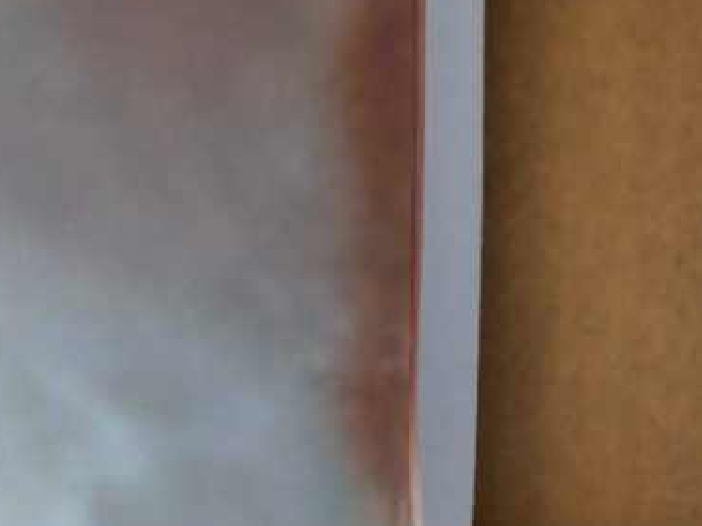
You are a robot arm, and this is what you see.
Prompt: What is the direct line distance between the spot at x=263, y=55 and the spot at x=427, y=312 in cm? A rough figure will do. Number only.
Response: 4

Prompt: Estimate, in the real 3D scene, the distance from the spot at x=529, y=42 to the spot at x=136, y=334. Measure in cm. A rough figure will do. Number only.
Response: 5

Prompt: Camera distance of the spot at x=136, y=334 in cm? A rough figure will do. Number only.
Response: 11

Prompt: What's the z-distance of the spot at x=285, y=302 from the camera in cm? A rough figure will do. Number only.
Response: 10

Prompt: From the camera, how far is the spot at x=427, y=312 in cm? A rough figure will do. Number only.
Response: 14

